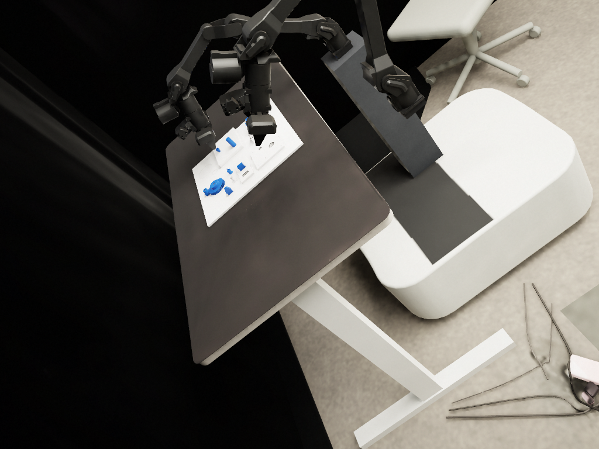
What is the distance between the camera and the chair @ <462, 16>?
The camera is 2.05 m from the chair @ <462, 16>.
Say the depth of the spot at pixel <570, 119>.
2.02 m.
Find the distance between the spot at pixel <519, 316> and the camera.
Approximately 1.69 m.
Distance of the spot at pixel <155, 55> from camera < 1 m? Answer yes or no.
no
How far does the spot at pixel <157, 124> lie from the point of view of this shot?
Roughly 2.63 m from the viewpoint.
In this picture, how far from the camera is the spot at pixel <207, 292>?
It's roughly 1.33 m from the lens.
